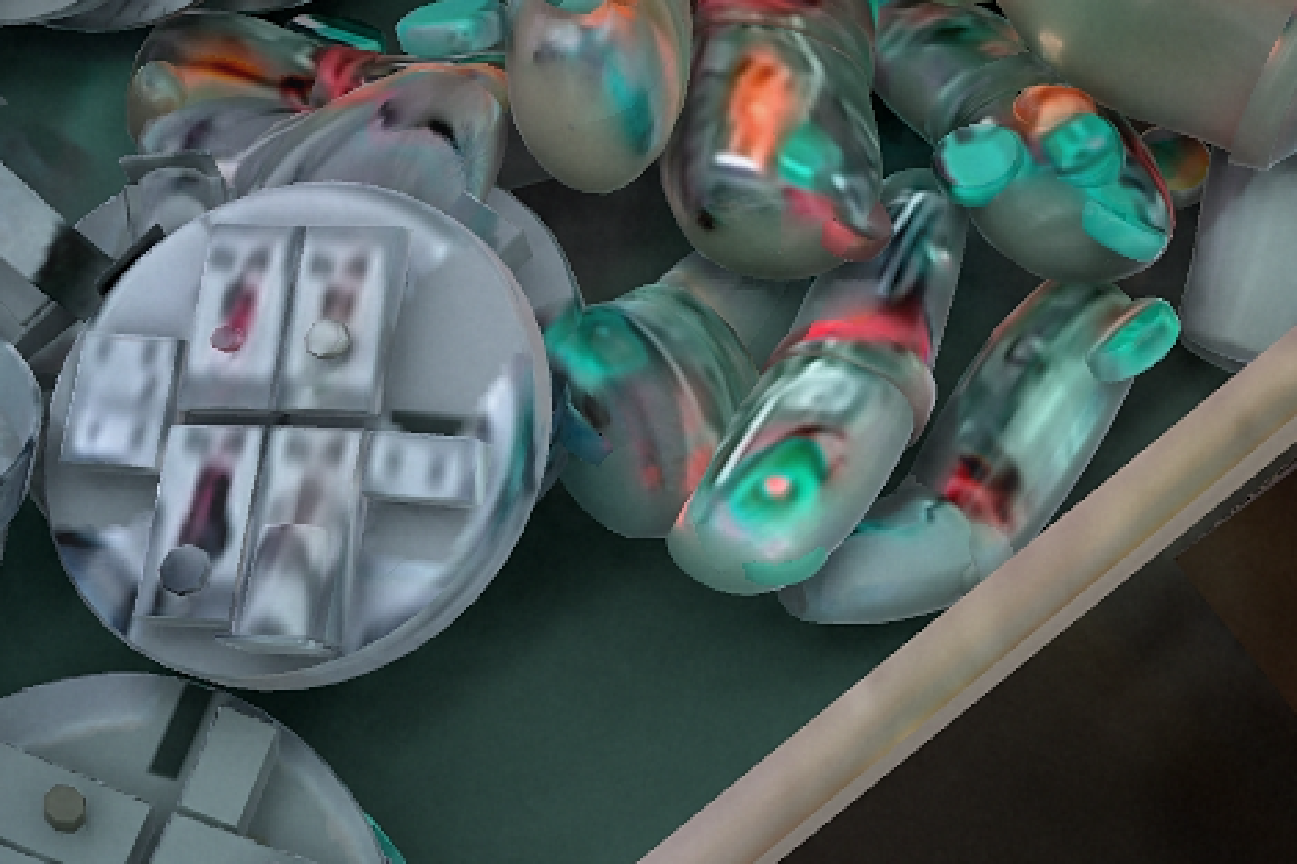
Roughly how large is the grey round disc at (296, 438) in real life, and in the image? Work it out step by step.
Physical size ≈ 11.4 cm
Edges: (216, 681), (380, 187)
Apparent size = √((380 − 216)² + (681 − 187)²) = 521 px
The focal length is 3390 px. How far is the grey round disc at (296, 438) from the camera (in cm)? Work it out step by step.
Depth = focal length × physical size ÷ apparent size = 3390 × 11.4 ÷ 521 = 74.2 cm
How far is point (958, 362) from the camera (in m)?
0.888
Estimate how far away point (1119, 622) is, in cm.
166.2
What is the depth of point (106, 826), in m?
0.725
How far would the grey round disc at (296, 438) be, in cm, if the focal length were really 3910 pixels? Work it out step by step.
Depth = focal length × physical size ÷ apparent size = 3910 × 11.4 ÷ 521 = 85.6 cm
